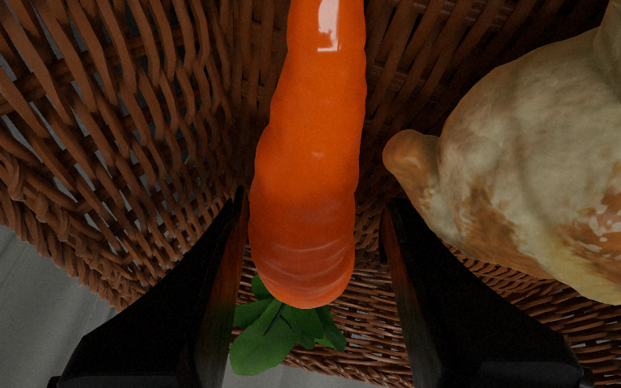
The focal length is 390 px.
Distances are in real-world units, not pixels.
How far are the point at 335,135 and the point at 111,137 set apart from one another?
5.6 cm

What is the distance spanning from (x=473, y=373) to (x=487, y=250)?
2.4 centimetres

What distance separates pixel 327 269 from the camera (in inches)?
5.07

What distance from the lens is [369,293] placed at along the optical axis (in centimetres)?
22.6

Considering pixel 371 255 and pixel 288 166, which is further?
pixel 371 255

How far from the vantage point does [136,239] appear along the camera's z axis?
145 millimetres

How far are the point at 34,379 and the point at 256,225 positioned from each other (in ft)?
1.118

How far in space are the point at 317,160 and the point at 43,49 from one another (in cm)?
5.8

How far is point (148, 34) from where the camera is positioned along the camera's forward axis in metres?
0.081

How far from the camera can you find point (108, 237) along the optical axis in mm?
124

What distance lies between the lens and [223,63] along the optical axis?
0.354 ft

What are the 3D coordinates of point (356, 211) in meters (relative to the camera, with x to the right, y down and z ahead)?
(0.019, 0.007, 0.161)

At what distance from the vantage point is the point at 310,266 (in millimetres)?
124

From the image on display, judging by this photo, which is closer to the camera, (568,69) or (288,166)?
(568,69)

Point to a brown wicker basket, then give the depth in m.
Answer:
(75, 242), 0.116 m

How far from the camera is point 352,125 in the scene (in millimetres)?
89

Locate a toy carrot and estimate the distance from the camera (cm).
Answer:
[288,160], 9.4 cm

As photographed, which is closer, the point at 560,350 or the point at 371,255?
the point at 560,350

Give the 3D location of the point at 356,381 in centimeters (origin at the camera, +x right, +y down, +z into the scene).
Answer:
(4.7, 19.4, 40.1)
